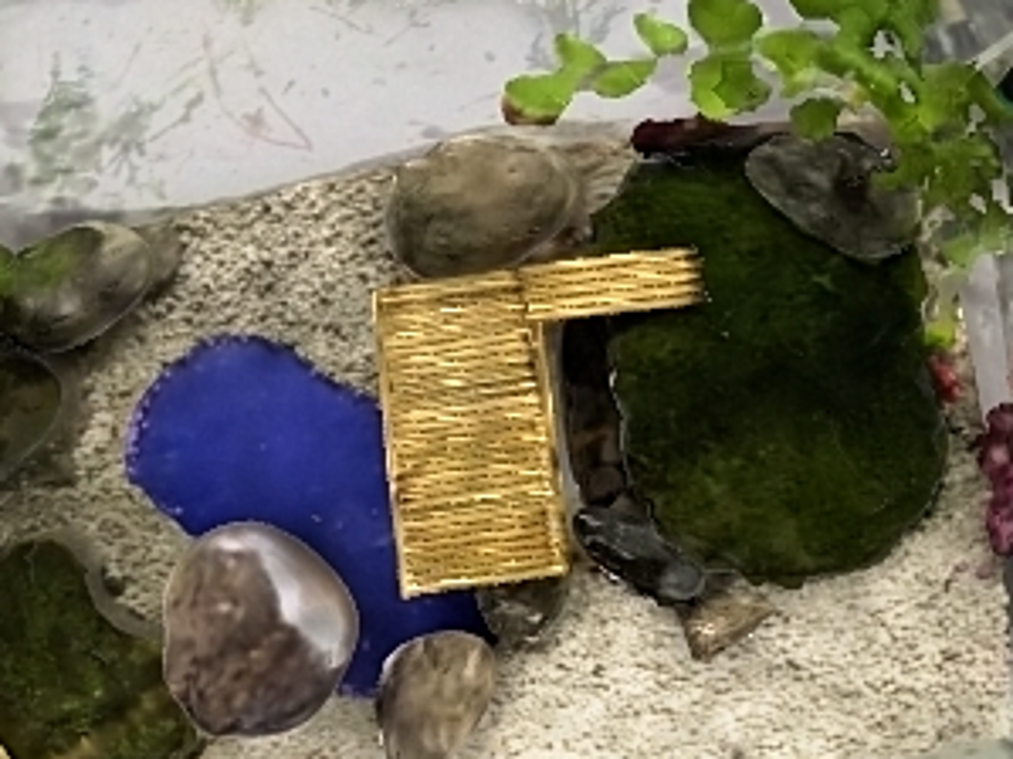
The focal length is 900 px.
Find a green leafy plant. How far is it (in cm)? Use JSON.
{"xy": [872, 5], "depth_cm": 16.2}
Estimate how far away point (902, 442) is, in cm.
27.4
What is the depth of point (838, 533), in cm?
28.0
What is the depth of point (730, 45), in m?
0.167
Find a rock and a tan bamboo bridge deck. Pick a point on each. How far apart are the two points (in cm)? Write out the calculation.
Rock: at (259, 611), depth ≈ 28.4 cm
Tan bamboo bridge deck: at (469, 418), depth ≈ 28.3 cm
Offset across the image ≈ 9.4 cm
Depth offset = 28.4 − 28.3 = 0.1 cm
Straight-line distance = √(offset across the image² + depth offset²) = √(9.4² + 0.1²) = 9.4 cm
